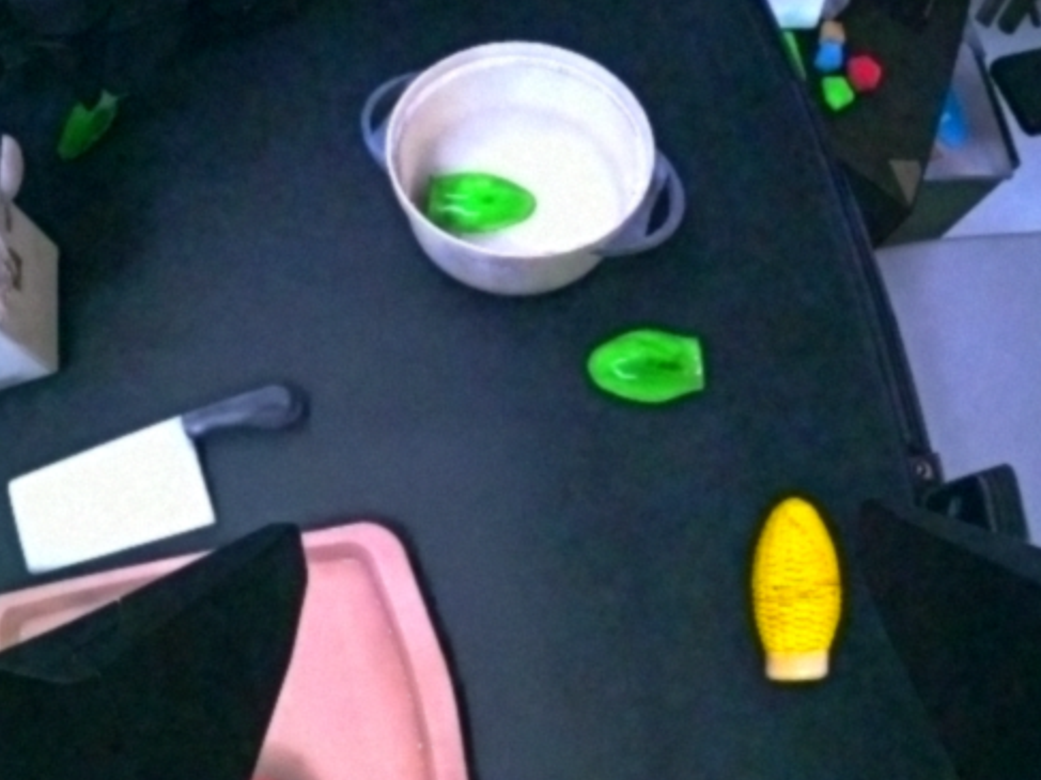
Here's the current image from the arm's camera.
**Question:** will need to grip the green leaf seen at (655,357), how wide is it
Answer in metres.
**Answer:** The real-world width of the green leaf seen at (655,357) is close to 0.034 m.

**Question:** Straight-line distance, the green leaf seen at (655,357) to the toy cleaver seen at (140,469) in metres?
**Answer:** The Euclidean distance from the green leaf seen at (655,357) to the toy cleaver seen at (140,469) measures 0.241 m.

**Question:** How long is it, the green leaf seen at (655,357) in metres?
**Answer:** A ruler laid along the green leaf seen at (655,357) would read about 0.053 m.

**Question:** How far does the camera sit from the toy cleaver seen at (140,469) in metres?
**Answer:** The toy cleaver seen at (140,469) is at a depth of 0.305 m.

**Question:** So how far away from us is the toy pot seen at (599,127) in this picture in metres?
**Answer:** The estimated depth of the toy pot seen at (599,127) from the camera is 0.346 m.

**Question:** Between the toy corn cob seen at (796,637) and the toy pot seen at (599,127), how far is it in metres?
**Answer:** As the crow flies, the toy pot seen at (599,127) to the toy corn cob seen at (796,637) is 0.251 m.

